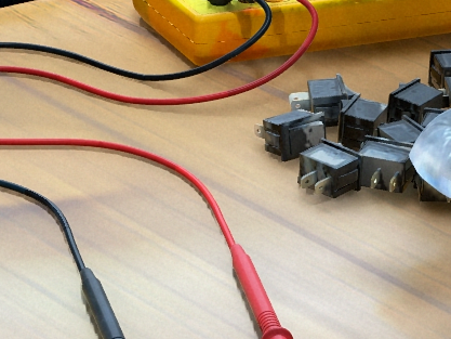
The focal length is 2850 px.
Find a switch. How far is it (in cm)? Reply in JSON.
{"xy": [327, 167], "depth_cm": 101.6}
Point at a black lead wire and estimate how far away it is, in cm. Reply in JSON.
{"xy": [9, 184], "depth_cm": 102.4}
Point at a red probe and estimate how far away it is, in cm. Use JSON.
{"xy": [275, 329], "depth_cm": 90.0}
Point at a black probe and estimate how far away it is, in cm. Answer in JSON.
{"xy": [100, 297], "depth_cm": 92.8}
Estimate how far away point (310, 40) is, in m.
1.107
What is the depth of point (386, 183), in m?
1.024
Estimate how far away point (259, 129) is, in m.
1.063
